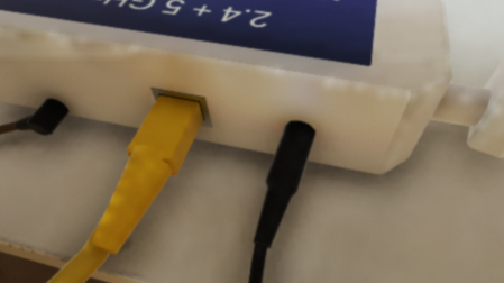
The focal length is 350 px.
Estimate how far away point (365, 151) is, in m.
0.098
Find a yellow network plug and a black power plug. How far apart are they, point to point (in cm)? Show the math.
Yellow network plug: at (170, 124), depth ≈ 9.1 cm
Black power plug: at (296, 152), depth ≈ 8.9 cm
Gap in the image plane ≈ 3.4 cm
Depth gap = 9.1 − 8.9 = 0.2 cm
Distance = √(gap in the image plane² + depth gap²) = √(3.4² + 0.2²) = 3.4 cm
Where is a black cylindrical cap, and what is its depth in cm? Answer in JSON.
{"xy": [48, 110], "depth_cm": 11.0}
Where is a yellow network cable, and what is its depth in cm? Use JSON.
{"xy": [73, 282], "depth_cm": 7.2}
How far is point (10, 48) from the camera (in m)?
0.097
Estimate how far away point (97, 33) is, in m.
0.090
